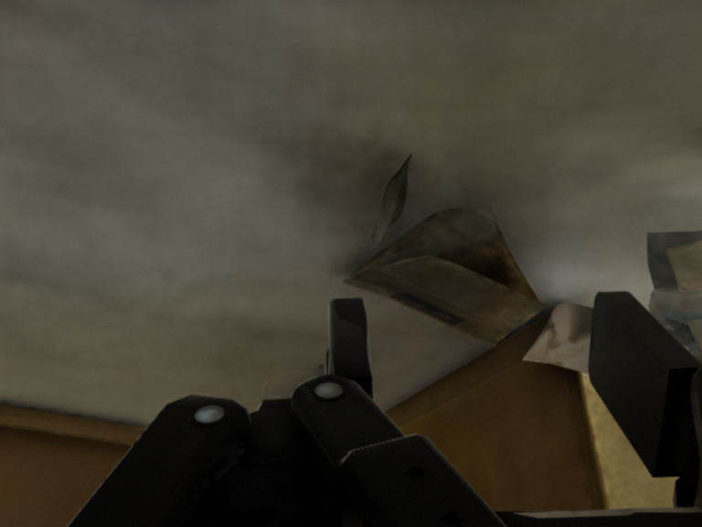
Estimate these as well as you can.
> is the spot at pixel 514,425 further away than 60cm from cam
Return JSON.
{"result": false}
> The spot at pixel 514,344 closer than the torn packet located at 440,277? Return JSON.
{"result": false}
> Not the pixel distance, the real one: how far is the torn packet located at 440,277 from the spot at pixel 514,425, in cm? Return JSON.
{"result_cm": 8.5}
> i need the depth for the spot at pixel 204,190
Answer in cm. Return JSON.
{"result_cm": 19.6}
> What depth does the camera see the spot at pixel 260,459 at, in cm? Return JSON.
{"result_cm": 11.4}
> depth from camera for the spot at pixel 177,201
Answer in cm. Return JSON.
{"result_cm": 20.0}
